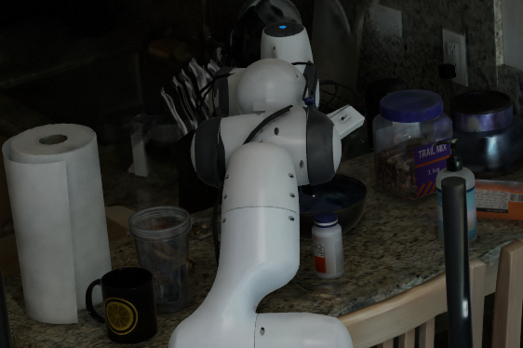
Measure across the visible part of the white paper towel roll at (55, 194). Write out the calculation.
Actual size ≈ 33.0 cm
Edges: (47, 124), (70, 323)
Size in pixels = √((70 − 47)² + (323 − 124)²) = 200 px
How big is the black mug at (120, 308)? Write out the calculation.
Actual size ≈ 12.4 cm
Edges: (116, 269), (125, 344)
Size in pixels = √((125 − 116)² + (344 − 269)²) = 76 px
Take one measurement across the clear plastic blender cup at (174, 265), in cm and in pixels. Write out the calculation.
Actual size ≈ 17.0 cm
Edges: (152, 206), (188, 303)
Size in pixels = √((188 − 152)² + (303 − 206)²) = 103 px
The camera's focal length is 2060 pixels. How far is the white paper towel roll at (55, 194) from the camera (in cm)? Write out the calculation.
Distance = focal length × actual size ÷ size in pixels = 2060 × 33.0 ÷ 200 = 339.9 cm
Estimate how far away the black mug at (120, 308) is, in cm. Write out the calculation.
Distance = focal length × actual size ÷ size in pixels = 2060 × 12.4 ÷ 76 = 336.1 cm
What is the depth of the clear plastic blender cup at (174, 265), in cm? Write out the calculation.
Distance = focal length × actual size ÷ size in pixels = 2060 × 17.0 ÷ 103 = 340.0 cm
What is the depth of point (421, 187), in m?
3.703
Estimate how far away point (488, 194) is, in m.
3.642
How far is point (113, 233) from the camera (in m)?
3.883
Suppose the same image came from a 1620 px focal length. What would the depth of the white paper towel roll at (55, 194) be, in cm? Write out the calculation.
Distance = focal length × actual size ÷ size in pixels = 1620 × 33.0 ÷ 200 = 267.3 cm
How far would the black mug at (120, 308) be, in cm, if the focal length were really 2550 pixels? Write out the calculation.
Distance = focal length × actual size ÷ size in pixels = 2550 × 12.4 ÷ 76 = 416.1 cm
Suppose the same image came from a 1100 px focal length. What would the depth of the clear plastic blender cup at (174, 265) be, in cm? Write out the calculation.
Distance = focal length × actual size ÷ size in pixels = 1100 × 17.0 ÷ 103 = 181.6 cm
